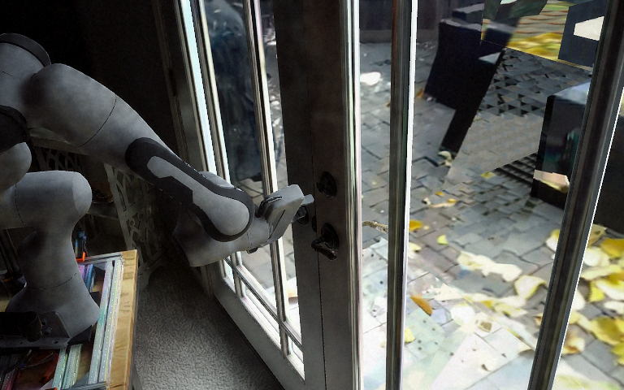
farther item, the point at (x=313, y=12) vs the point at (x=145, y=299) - The point at (x=145, y=299)
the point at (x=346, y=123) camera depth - 44.5 inches
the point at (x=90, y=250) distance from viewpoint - 108.1 inches
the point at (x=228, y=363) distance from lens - 86.8 inches
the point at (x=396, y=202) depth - 42.2 inches
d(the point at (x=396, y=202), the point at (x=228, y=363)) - 54.4 inches
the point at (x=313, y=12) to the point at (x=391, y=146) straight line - 12.0 inches
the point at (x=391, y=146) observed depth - 40.3 inches
